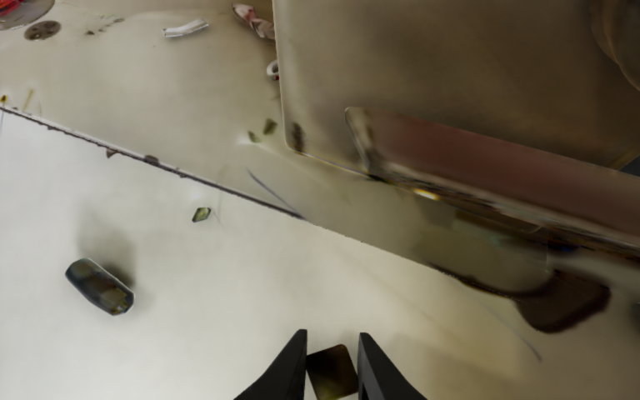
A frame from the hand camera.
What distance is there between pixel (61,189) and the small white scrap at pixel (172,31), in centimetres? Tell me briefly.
They're about 13.7 cm apart.
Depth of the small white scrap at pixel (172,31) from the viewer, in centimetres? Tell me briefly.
The small white scrap at pixel (172,31) sits about 22.7 cm away.
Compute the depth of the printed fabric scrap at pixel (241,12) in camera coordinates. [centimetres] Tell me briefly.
The depth is 23.2 cm.
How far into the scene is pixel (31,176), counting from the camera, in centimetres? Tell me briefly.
I'd estimate 16.8 cm.
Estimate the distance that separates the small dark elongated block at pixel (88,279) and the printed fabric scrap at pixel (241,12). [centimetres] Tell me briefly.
Approximately 20.5 cm.
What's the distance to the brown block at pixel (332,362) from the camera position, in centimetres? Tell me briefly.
Around 10.2 cm.
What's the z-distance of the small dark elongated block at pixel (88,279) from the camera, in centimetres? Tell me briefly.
It's about 12.7 cm away.
